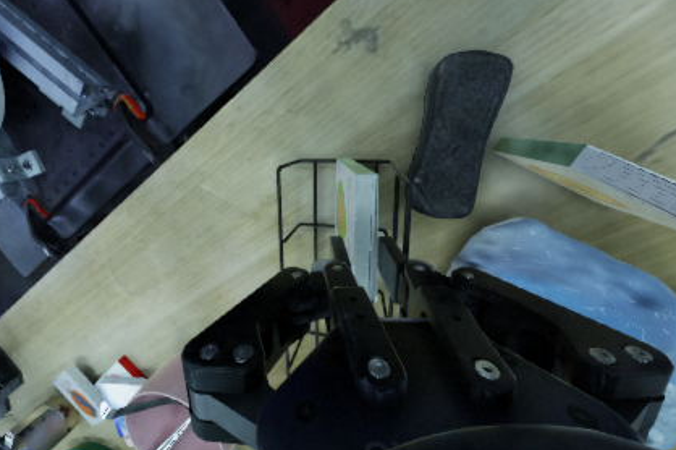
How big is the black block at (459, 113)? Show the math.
Real span ≈ 12.6 cm
Edge pixels: (429, 216), (478, 50)
Span in the image = √((478 - 429)² + (216 - 50)²) = 173 px
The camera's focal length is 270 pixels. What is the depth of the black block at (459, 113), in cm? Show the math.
Depth = focal length · real span / span in the image = 270 · 12.6 / 173 = 19.7 cm
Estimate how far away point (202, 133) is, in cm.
29.6
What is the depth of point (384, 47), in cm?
23.4
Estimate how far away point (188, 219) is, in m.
0.328
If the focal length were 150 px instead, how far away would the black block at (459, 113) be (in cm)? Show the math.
Depth = focal length · real span / span in the image = 150 · 12.6 / 173 = 10.9 cm
